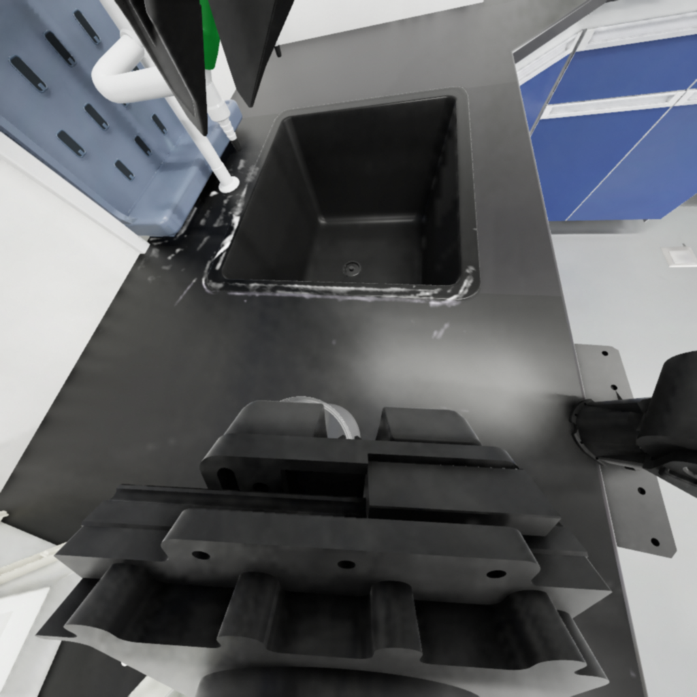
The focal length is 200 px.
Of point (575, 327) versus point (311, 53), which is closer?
point (311, 53)

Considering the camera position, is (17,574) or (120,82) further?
(120,82)

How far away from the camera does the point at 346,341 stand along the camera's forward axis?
28.7 cm

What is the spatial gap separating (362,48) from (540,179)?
0.90 meters

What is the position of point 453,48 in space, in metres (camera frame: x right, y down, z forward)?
(0.260, -0.742, 0.504)

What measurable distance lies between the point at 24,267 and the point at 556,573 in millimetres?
576

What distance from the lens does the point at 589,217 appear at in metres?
1.03

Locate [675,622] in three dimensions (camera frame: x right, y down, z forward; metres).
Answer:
(1.042, 0.873, 0.649)

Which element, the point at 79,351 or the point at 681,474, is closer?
the point at 681,474

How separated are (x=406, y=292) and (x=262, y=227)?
37.9 centimetres

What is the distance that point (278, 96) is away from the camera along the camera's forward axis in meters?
0.56

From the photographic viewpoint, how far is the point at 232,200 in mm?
433

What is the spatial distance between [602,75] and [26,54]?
4.487 feet

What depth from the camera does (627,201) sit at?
0.95m

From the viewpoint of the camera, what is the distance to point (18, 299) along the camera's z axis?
28.8 cm

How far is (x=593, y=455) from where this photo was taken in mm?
204

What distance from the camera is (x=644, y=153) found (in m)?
0.79
